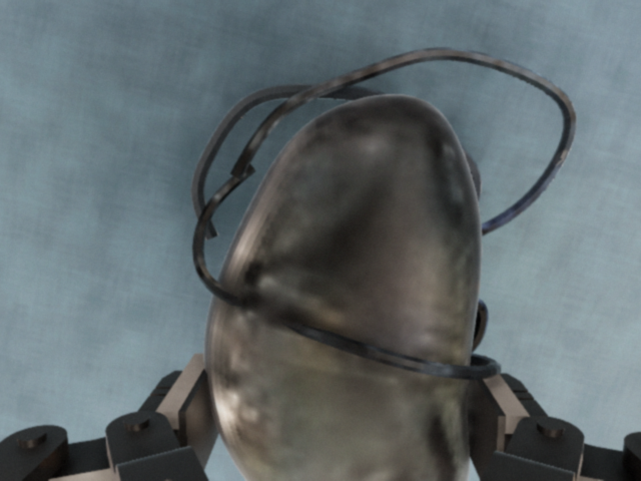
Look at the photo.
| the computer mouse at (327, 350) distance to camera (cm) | 11.7 |
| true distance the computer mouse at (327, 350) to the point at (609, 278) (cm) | 13.3 |
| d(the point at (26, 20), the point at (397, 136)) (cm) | 14.3 |
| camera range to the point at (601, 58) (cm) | 18.4 |
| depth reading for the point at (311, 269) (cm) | 11.5 |
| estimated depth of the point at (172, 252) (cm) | 19.6 |
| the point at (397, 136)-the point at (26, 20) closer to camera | point at (397, 136) |
